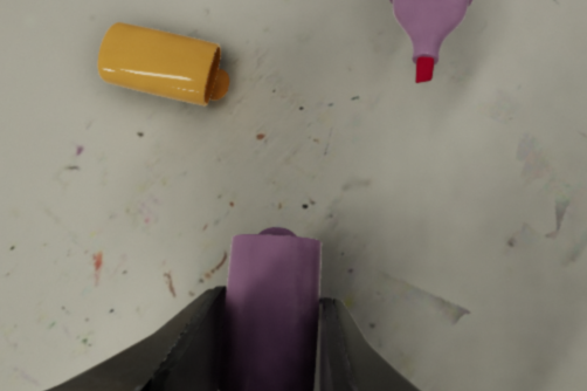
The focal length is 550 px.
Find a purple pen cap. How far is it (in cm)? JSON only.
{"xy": [275, 274], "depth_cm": 13.6}
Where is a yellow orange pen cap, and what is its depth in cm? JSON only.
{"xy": [174, 59], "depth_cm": 19.9}
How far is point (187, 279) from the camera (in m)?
0.199
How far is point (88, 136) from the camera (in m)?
0.210
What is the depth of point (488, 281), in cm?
20.4
